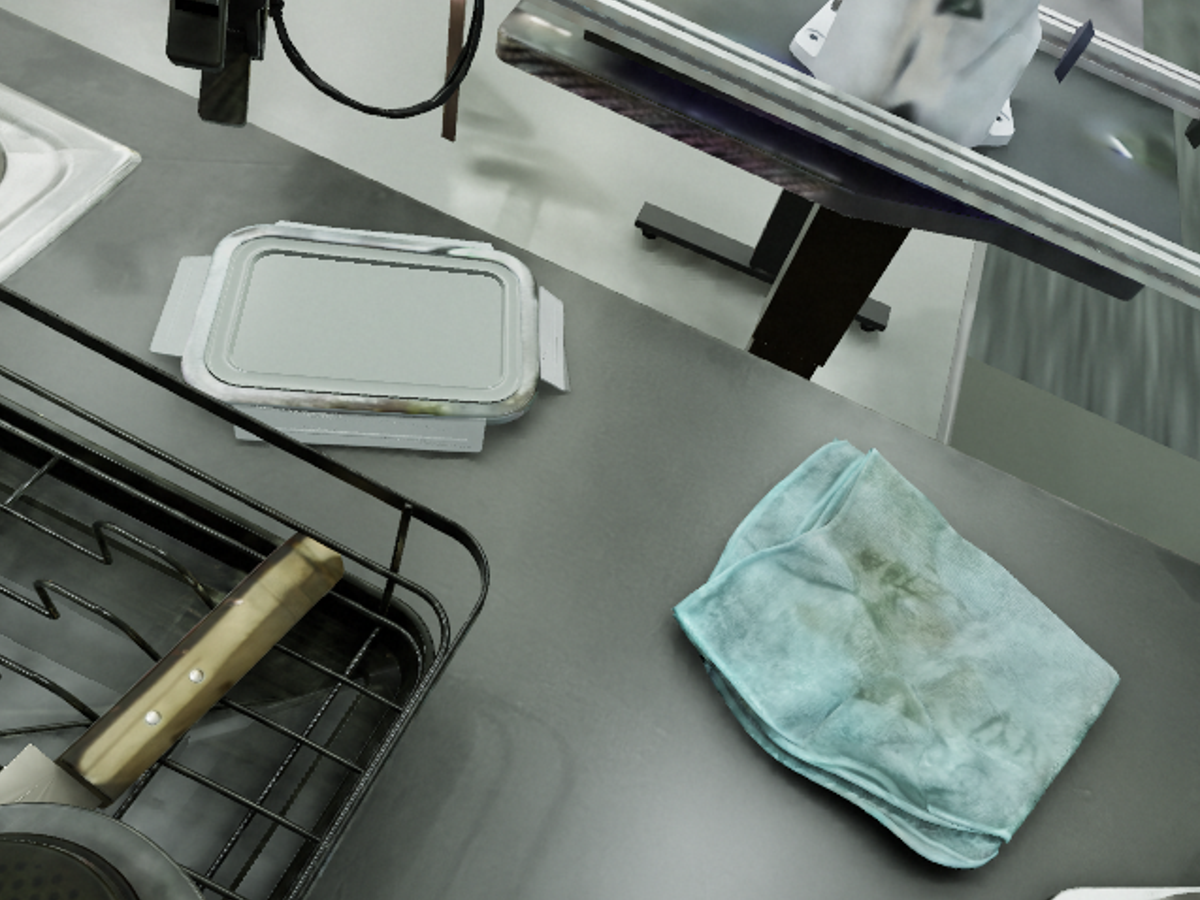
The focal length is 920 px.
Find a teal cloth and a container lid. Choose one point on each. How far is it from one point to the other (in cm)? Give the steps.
Teal cloth: pixel (841, 569), depth ≈ 49.2 cm
Container lid: pixel (249, 298), depth ≈ 50.1 cm
Difference across the image ≈ 35.4 cm
Depth difference = 50.1 − 49.2 = 0.9 cm
Total distance = √(difference across the image² + depth difference²) = √(35.4² + 0.9²) = 35.4 cm
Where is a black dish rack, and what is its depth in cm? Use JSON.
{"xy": [373, 671], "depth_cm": 39.2}
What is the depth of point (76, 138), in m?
0.535
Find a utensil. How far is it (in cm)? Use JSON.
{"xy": [262, 592], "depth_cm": 34.7}
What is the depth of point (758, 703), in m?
0.436
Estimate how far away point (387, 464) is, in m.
0.475
